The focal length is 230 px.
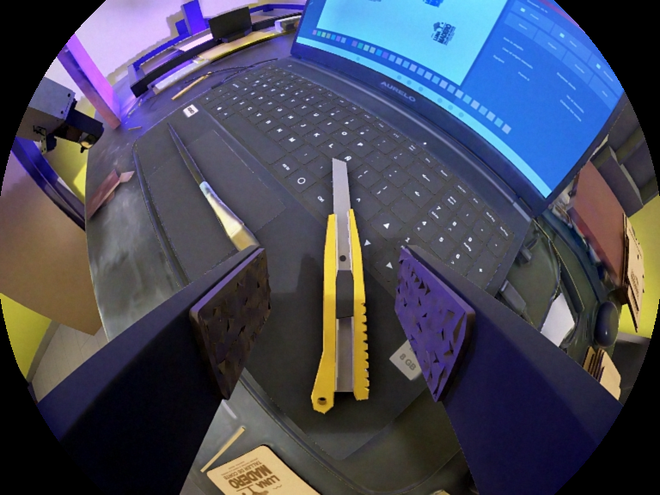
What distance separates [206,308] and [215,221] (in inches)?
4.76

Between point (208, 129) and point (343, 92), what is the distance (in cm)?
13.9

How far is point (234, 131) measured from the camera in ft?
0.578

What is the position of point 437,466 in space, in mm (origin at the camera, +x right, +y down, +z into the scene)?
(72, 147, 92)

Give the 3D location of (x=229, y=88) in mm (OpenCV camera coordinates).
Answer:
(-119, -189, 209)

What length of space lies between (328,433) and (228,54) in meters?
0.585

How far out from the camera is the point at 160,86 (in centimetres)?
29.3

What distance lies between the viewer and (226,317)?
0.150ft

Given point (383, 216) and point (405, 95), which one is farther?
point (405, 95)

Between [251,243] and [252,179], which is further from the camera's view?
[252,179]

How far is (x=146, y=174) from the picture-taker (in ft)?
0.530

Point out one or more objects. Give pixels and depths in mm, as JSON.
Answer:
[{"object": "yellow utility knife", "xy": [343, 358], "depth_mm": 107}, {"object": "reddish-brown book", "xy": [583, 210], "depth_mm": 153}, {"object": "rectangular framed panel", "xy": [233, 21], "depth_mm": 299}, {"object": "paintbrush", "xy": [242, 241], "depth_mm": 132}]

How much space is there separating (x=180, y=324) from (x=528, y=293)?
213 mm

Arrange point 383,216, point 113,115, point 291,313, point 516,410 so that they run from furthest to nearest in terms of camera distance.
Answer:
point 113,115, point 383,216, point 291,313, point 516,410

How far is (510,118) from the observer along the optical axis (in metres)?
0.128

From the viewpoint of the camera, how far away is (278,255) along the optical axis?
13.3 centimetres

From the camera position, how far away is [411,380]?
0.107 metres

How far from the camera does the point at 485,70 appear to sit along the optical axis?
121 millimetres
